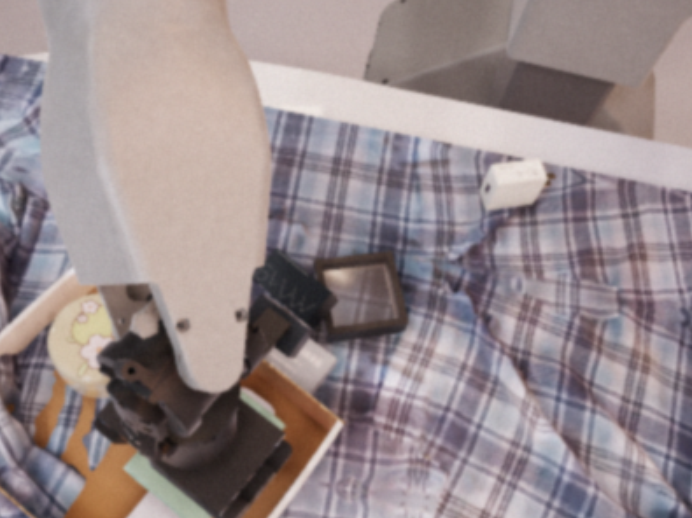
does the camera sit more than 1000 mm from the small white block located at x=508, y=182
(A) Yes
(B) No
B
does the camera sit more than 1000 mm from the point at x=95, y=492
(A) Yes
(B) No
B
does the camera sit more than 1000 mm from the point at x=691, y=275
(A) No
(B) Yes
A
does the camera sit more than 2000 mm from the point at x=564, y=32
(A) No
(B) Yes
A
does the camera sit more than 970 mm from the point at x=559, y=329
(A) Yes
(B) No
B
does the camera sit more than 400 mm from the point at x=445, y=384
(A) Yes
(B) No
A
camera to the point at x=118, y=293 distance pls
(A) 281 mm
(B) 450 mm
B
